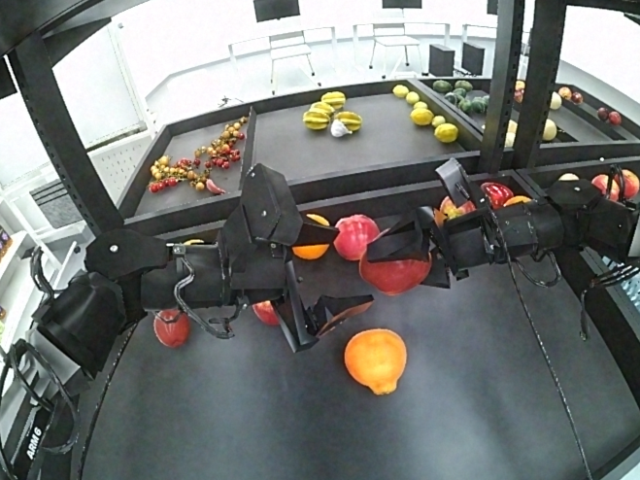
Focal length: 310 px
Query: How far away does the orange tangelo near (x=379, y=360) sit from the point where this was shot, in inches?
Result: 16.5 inches.
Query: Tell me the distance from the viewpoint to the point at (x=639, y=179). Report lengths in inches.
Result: 29.1 inches.
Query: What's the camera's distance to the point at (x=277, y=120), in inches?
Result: 49.1 inches.
